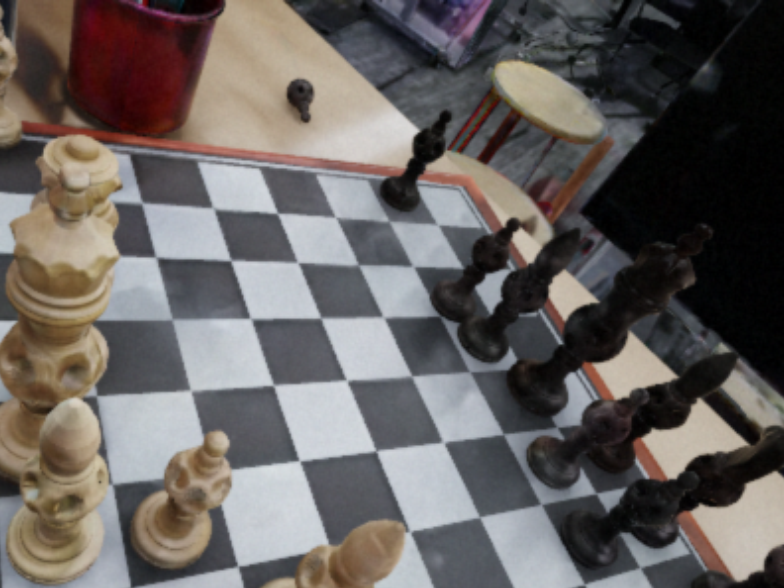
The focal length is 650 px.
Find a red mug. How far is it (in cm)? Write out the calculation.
Pixel: (107, 78)
Opposite edges: (67, 67), (203, 67)
Apparent size = 203 - 67 = 136 px
Physical size ≈ 8.1 cm
Depth = focal length × physical size / apparent size = 650 × 8.1 / 136 = 38.7 cm
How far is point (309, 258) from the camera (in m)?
0.367
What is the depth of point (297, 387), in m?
0.307
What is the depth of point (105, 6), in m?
0.350
